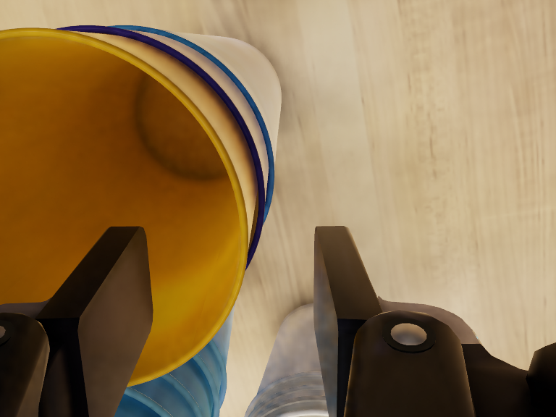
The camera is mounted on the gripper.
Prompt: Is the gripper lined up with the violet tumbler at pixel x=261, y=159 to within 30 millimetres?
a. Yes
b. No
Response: a

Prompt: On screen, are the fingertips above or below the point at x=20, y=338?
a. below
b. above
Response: b

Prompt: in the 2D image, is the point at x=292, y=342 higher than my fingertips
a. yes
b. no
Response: b

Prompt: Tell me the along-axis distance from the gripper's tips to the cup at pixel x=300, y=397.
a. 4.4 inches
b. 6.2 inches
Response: a

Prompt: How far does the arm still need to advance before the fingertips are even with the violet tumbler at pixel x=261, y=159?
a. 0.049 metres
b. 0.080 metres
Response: a

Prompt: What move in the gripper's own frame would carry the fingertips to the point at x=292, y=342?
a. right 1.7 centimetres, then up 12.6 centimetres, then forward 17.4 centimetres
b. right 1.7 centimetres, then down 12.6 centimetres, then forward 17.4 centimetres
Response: b

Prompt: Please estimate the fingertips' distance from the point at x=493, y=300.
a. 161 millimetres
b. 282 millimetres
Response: b

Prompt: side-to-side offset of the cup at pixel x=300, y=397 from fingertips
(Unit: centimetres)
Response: right 1.9 centimetres

